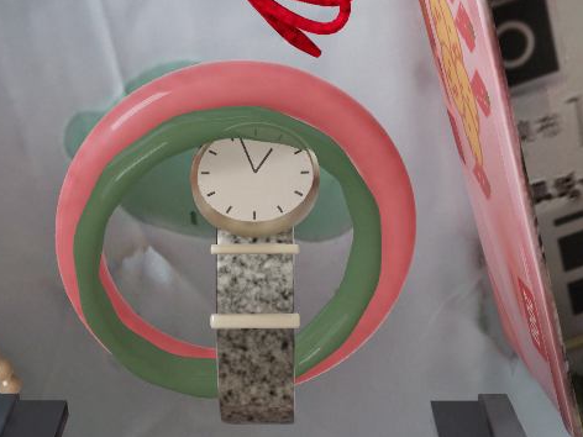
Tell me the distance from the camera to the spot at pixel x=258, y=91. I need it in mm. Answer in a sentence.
Seen from the camera, the spot at pixel x=258, y=91 lies at a depth of 196 mm.

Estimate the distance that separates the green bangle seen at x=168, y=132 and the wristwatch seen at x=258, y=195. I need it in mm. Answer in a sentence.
distance from the green bangle seen at x=168, y=132 to the wristwatch seen at x=258, y=195 is roughly 23 mm

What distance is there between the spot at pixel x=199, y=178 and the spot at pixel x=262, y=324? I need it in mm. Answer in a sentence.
From the spot at pixel x=199, y=178 to the spot at pixel x=262, y=324 it is 33 mm.

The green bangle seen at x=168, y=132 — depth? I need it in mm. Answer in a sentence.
From the lens, the green bangle seen at x=168, y=132 is about 186 mm away.

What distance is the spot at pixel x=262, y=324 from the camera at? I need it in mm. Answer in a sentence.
The z-distance from the camera to the spot at pixel x=262, y=324 is 183 mm.

